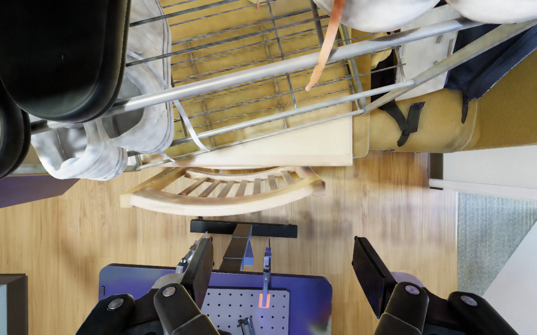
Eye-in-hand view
What three-part shift, in the hand's frame, reaches the metal shoe rack seen at 372,46? Right: 7.7 centimetres, up: 13.2 centimetres, forward: 7.5 centimetres.
Report the horizontal and vertical correction that brings the gripper in line with pixel 30,120. Left: 32.3 centimetres, up: 6.5 centimetres.
Please report the distance between the fingertips and the chair seen at 199,204. 38.7 centimetres.
how to center the jaws on pixel 370,2? left or right, up or down, how much Right: 5.6 centimetres, up: 14.9 centimetres.
Where do I need to move, side to side and up and down, to be pointing at pixel 195,84? Left: 6.8 centimetres, up: 10.1 centimetres.
